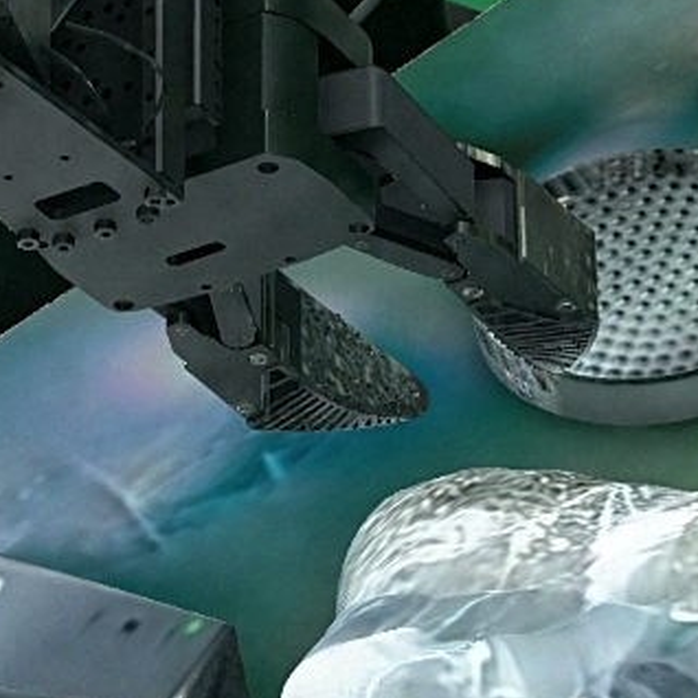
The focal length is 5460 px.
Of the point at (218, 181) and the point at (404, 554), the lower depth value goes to the point at (218, 181).
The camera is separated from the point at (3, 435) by 5.5 ft.
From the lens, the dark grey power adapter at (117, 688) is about 5.1 ft away.
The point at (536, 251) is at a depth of 4.5 ft.
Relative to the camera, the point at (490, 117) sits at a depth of 5.8 ft.
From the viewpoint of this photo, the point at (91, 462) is 5.5 ft away.
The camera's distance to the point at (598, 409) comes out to 5.4 ft.
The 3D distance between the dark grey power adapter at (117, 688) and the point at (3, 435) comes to 0.5 ft.
